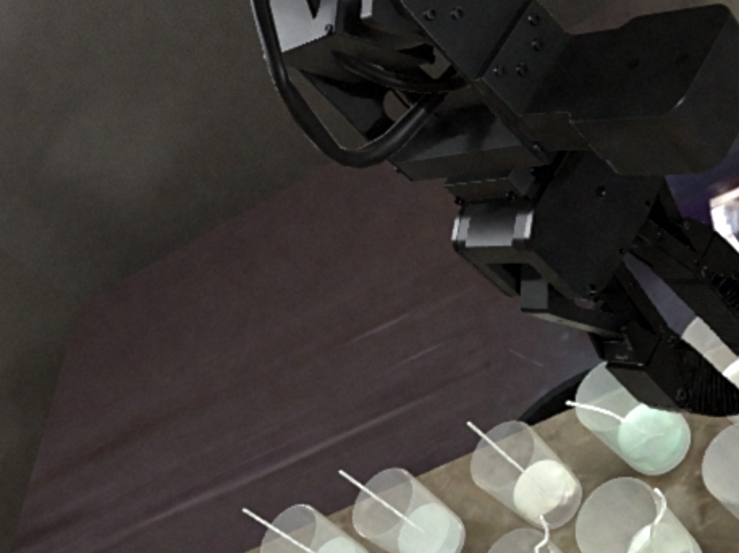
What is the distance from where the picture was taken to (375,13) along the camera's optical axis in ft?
1.15

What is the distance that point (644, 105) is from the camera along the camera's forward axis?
1.032 ft

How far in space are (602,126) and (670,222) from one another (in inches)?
5.83

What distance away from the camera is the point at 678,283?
0.48 meters

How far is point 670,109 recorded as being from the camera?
30.5 centimetres

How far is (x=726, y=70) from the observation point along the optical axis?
31.3 centimetres

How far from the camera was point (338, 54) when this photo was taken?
395mm

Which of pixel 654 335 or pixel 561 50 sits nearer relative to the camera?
pixel 561 50

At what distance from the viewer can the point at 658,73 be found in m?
0.32

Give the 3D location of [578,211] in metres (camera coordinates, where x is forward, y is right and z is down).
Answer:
(0.413, 0.082, -0.026)

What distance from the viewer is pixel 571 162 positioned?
411 millimetres

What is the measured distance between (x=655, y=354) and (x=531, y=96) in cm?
14.7

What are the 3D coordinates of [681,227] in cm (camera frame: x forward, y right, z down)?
(45.9, 13.8, -2.2)

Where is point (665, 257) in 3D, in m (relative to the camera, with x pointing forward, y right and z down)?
(0.466, 0.132, -0.008)

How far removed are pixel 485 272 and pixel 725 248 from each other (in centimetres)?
11.6

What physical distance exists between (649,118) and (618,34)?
5.3cm

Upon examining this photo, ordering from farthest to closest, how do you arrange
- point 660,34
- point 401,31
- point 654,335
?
point 654,335 → point 401,31 → point 660,34

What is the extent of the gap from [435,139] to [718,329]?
175 mm

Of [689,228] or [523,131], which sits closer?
[523,131]

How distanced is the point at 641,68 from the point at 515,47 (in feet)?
0.17

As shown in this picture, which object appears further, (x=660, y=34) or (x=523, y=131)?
(x=523, y=131)

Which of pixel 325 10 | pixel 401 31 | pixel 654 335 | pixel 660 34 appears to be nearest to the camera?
pixel 660 34

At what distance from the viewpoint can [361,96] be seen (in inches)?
17.55
